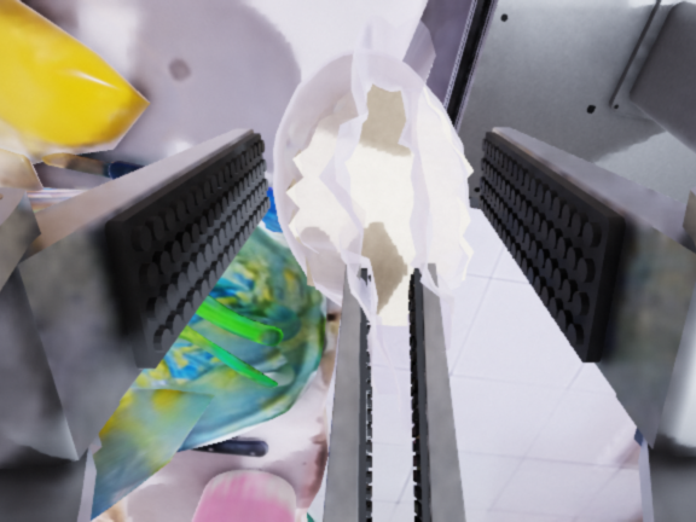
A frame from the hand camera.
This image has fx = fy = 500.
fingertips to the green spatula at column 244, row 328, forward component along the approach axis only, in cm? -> 25 cm
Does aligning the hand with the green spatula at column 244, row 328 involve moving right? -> no
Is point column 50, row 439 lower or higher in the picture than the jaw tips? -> lower
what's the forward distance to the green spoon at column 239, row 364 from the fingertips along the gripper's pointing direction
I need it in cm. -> 26 cm
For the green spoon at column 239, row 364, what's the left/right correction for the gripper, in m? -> left 0.13 m
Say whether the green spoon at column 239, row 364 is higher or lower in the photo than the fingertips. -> lower
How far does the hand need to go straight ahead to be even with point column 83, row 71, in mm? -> 203 mm
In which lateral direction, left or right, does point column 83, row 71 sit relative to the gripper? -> left
